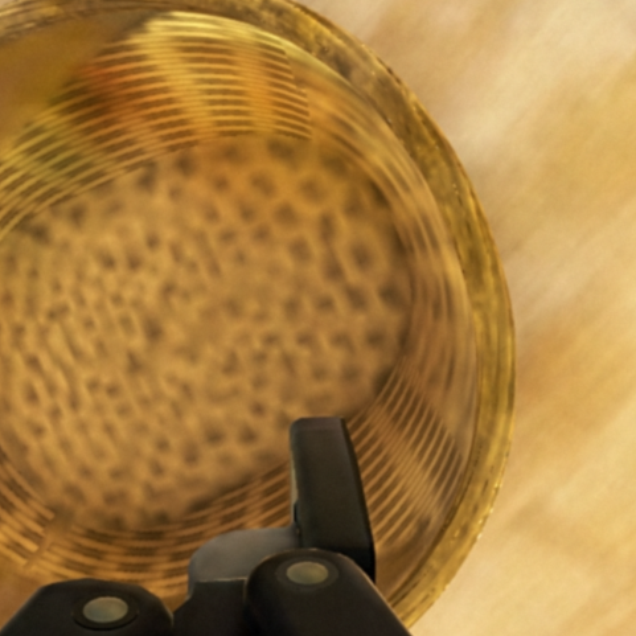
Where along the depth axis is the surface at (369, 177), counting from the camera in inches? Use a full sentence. The photo places the surface at (369, 177) at a depth of 11.8 inches.
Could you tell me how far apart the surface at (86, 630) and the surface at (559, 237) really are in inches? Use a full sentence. The segment joining the surface at (86, 630) and the surface at (559, 237) has a length of 8.4 inches.
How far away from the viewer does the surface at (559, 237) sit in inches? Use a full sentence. Judging by eye, the surface at (559, 237) is 12.0 inches from the camera.
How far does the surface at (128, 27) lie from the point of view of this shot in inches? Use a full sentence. The surface at (128, 27) appears at a camera distance of 10.4 inches.
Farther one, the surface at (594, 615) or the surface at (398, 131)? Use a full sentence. Comparing the surface at (594, 615) with the surface at (398, 131), the object at greater depth is the surface at (594, 615).
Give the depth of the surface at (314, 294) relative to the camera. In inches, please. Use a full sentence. The range from the camera to the surface at (314, 294) is 12.4 inches.
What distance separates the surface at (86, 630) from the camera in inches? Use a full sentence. Looking through the camera, the surface at (86, 630) is about 4.4 inches away.
